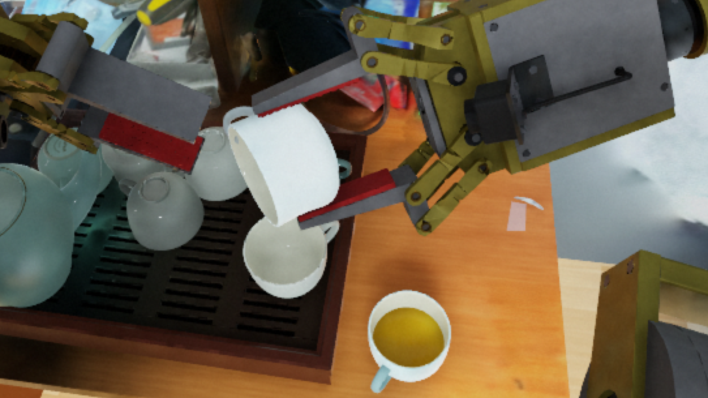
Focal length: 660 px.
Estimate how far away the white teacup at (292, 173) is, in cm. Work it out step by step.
True span ≈ 5.5 cm
Endpoints: (267, 115), (310, 211)
Apparent span = √((310 − 267)² + (211 − 115)²) = 105 px
Depth = focal length × true span / apparent span = 660 × 5.5 / 105 = 34.6 cm
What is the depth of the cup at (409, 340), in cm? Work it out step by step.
True span ≈ 6.7 cm
Endpoints: (407, 291), (411, 382)
Apparent span = √((411 − 407)² + (382 − 291)²) = 91 px
Depth = focal length × true span / apparent span = 660 × 6.7 / 91 = 48.6 cm
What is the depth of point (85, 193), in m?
0.538
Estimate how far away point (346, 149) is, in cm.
62.4
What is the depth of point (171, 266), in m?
0.560
